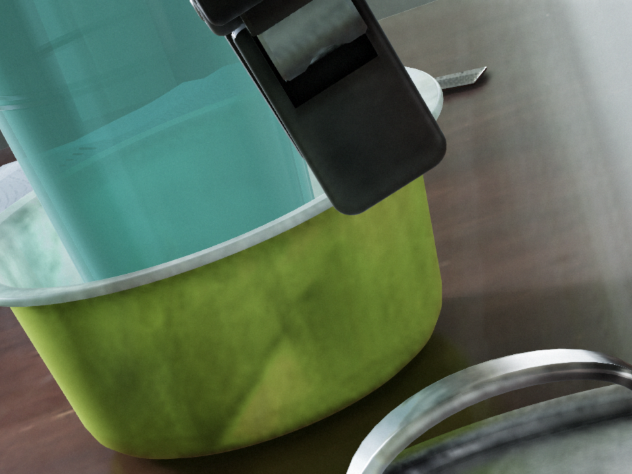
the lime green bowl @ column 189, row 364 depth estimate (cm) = 61.1
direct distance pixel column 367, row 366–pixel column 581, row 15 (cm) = 34.4
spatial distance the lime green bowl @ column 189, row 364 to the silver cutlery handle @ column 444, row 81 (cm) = 31.3
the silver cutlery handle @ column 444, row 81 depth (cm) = 90.3
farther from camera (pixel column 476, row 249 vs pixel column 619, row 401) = pixel column 476, row 249
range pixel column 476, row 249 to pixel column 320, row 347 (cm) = 11.6
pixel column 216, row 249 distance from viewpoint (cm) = 58.9
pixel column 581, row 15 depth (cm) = 93.7
